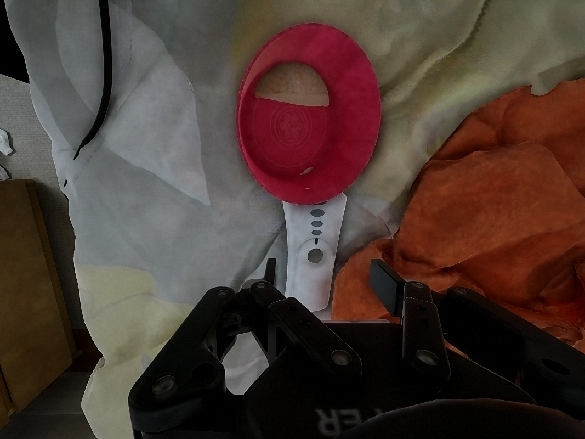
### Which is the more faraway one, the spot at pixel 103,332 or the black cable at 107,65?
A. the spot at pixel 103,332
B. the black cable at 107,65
A

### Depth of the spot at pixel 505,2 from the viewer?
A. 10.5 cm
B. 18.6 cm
B

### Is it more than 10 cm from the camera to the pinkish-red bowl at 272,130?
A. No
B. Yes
B

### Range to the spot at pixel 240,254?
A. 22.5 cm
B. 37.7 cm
A

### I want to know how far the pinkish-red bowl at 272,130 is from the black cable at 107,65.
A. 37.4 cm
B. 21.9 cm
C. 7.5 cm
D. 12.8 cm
D

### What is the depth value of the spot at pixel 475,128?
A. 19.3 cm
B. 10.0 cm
A

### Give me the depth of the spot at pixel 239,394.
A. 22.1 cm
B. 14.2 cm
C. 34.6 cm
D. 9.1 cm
A

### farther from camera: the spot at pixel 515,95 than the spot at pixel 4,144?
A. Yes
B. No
B

